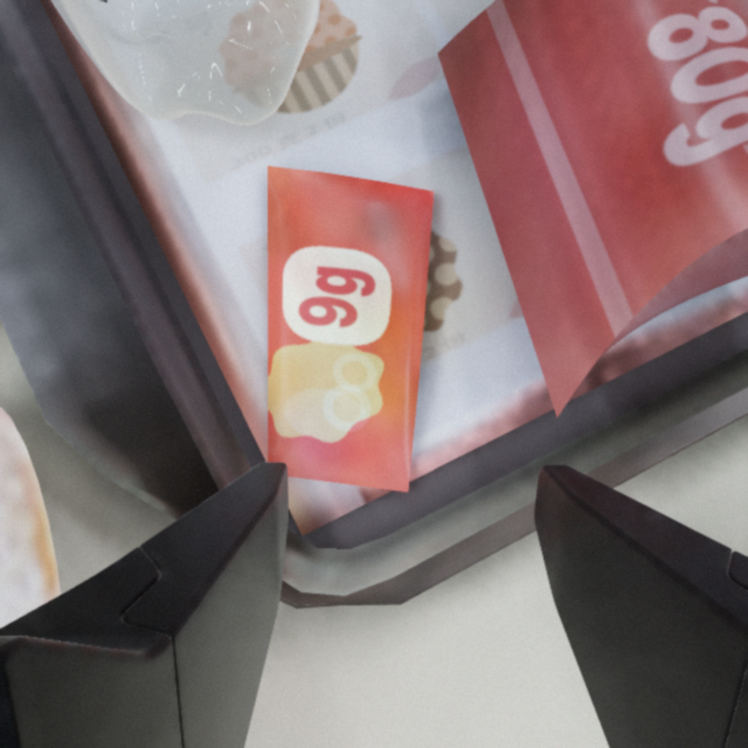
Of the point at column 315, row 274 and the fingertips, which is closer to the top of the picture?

the point at column 315, row 274

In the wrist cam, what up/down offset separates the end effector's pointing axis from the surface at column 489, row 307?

9 millimeters up

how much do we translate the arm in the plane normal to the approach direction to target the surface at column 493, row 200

25 millimeters to the right and 38 millimeters up

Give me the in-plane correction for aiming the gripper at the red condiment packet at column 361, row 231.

7 millimeters to the left and 29 millimeters up

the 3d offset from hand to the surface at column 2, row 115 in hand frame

99 millimeters to the left, 58 millimeters up and 92 millimeters forward

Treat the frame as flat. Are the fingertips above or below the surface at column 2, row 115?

below

